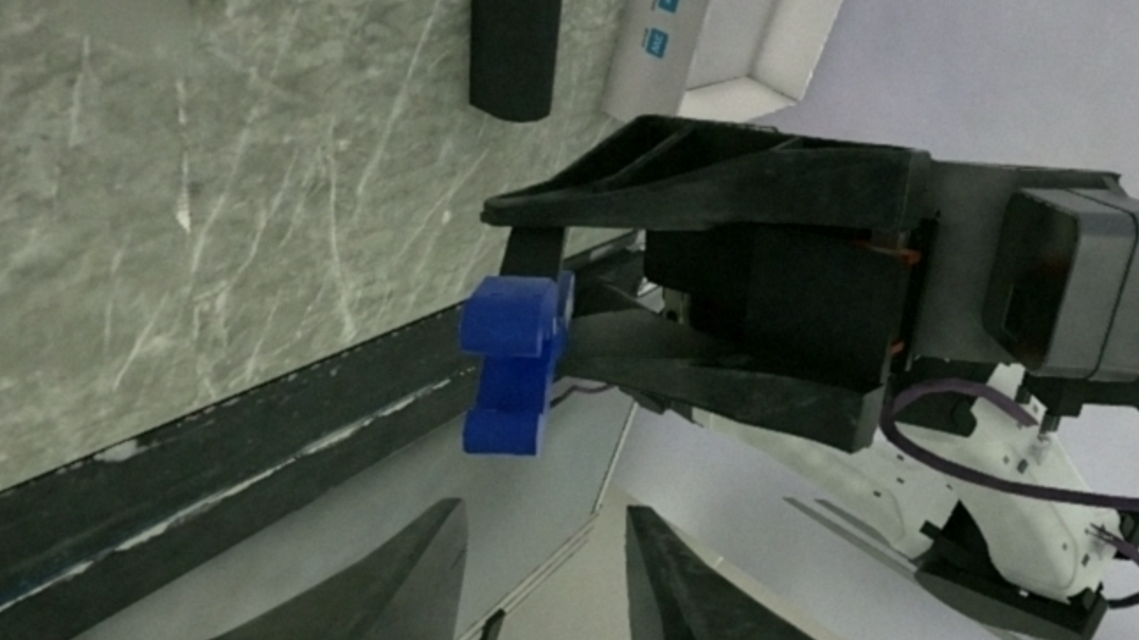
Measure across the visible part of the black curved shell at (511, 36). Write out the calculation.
Physical size ≈ 4.9 cm
Opposite edges: (469, 36), (558, 38)
Apparent size = √((558 − 469)² + (38 − 36)²) = 89 px
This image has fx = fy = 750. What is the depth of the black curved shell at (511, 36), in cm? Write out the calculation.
Distance = focal length × physical size / apparent size = 750 × 4.9 / 89 = 41.3 cm
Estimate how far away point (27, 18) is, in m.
0.248
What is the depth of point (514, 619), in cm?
164.2
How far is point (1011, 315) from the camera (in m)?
0.218
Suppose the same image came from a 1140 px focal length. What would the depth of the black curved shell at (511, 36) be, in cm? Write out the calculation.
Distance = focal length × physical size / apparent size = 1140 × 4.9 / 89 = 62.8 cm
